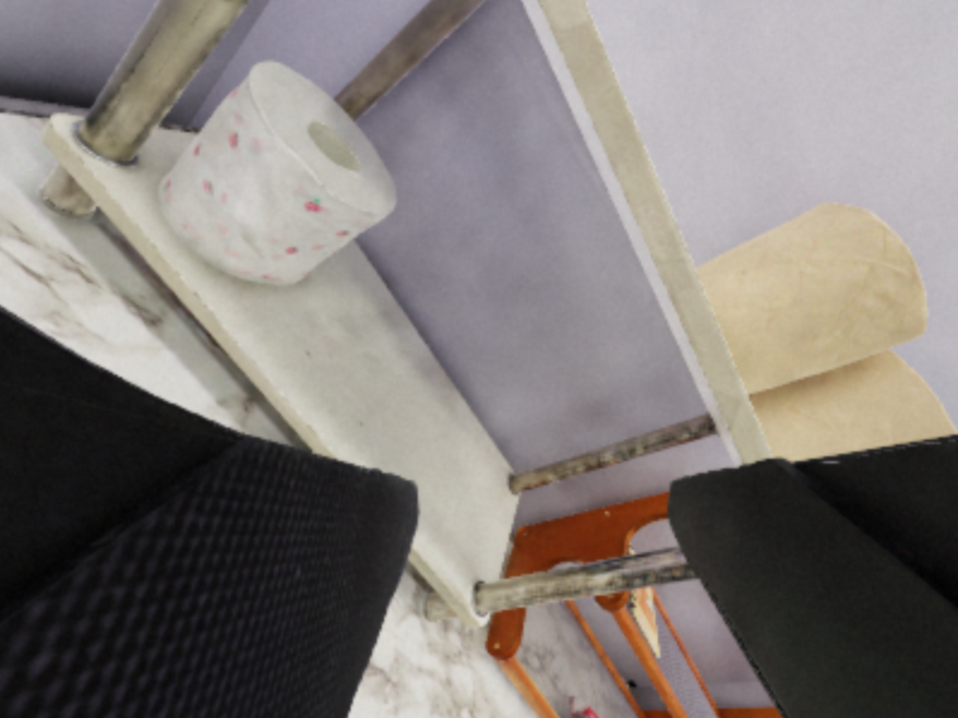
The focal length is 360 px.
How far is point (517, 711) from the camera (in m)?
0.430
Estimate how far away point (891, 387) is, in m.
0.239
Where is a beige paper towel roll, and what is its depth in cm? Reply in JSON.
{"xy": [855, 286], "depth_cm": 20.7}
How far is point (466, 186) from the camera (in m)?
0.380
